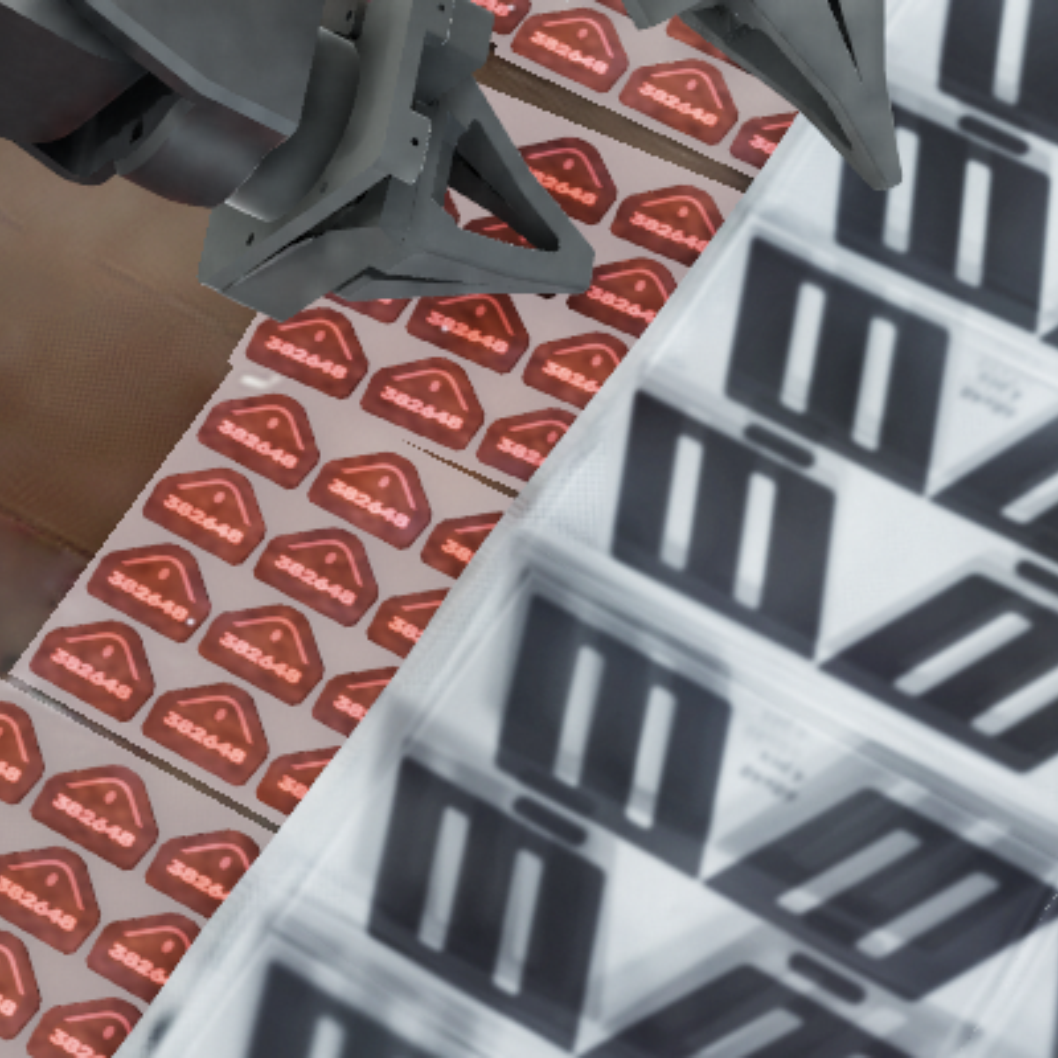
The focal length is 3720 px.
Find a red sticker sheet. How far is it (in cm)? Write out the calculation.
Location: (268, 514)
Endpoints: (148, 753), (370, 425)
Size in pixels = √((370 - 148)² + (753 - 425)²) = 396 px
True size ≈ 12.2 cm
Depth = focal length × true size / size in pixels = 3720 × 12.2 / 396 = 114.6 cm
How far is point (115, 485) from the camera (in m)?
1.115
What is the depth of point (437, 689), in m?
1.074
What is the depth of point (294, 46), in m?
1.021
